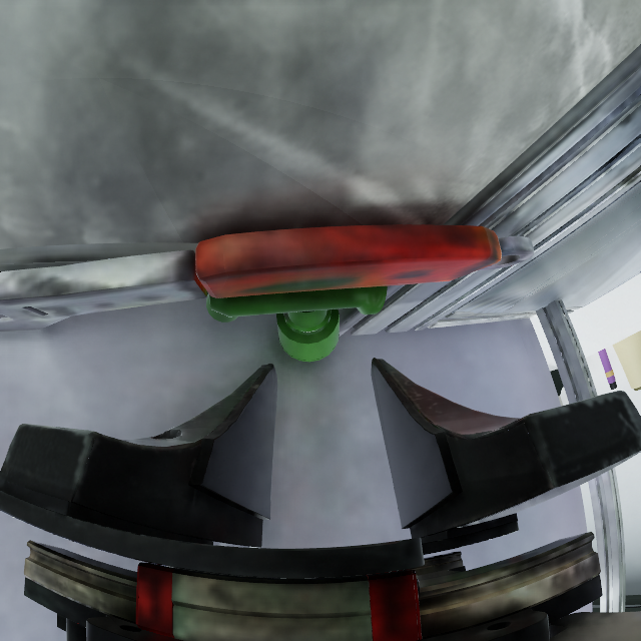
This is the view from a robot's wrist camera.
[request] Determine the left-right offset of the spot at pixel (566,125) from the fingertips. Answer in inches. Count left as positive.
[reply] -3.1
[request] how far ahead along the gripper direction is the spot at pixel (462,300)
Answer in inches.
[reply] 2.3
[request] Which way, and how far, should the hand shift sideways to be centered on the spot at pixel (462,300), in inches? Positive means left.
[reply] -3.8
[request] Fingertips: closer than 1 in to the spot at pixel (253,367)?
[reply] No.
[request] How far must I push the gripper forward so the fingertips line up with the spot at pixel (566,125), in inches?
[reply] 0.4
